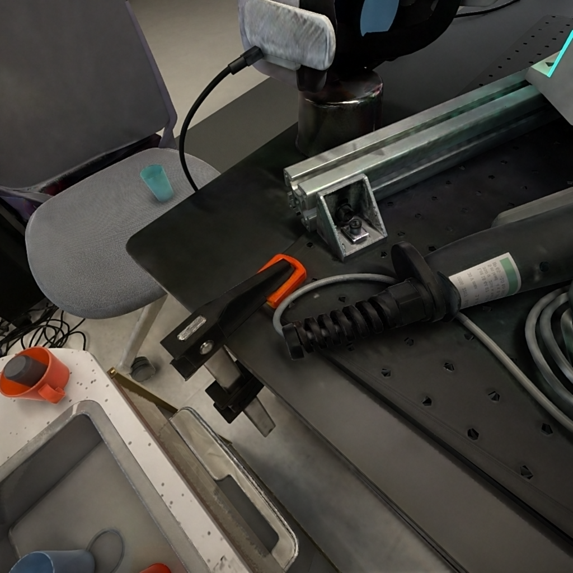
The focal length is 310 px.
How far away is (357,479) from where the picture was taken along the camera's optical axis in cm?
75.7

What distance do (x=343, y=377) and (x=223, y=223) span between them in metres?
0.178

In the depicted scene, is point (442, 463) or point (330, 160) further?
point (330, 160)

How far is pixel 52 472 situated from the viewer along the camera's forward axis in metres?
0.365

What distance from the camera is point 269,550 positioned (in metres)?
0.374

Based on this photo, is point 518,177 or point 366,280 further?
point 518,177

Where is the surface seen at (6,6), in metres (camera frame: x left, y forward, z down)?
(0.529, 0.591, -0.528)

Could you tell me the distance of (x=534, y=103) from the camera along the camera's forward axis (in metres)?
0.266

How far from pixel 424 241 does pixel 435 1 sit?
232 millimetres

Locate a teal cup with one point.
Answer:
(159,187)

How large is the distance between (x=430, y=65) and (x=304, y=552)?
0.777m

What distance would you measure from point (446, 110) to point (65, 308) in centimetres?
66.2

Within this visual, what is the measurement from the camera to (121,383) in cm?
38.9

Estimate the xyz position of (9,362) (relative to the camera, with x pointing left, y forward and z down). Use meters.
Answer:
(0.299, 0.338, 0.082)

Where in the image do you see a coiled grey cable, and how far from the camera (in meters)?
[567,293], 0.183 meters

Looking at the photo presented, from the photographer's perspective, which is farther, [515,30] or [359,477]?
[359,477]

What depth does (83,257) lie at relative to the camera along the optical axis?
0.622 m

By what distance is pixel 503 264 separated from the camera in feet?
0.580

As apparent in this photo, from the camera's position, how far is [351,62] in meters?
0.318
